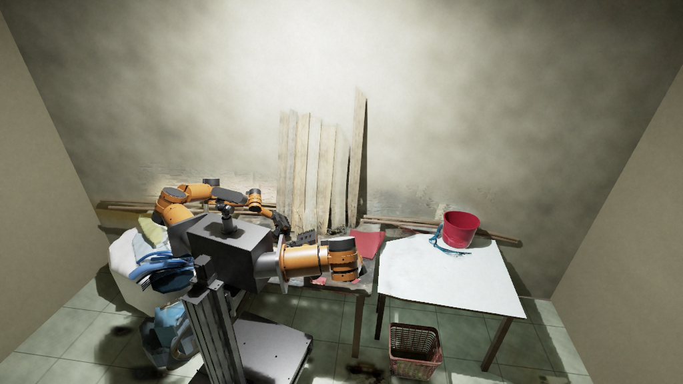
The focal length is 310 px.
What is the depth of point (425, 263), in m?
2.207
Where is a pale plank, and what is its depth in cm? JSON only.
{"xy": [313, 138], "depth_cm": 217.9}
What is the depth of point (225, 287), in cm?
146.0
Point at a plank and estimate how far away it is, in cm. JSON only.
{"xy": [285, 139], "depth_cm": 218.9}
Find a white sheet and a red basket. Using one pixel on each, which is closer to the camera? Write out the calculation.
White sheet: pixel (463, 283), depth ~ 206.0 cm
Red basket: pixel (407, 357), depth ~ 235.9 cm
Compare the depths: 206.0 < 235.9
Answer: white sheet
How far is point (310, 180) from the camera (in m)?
2.231
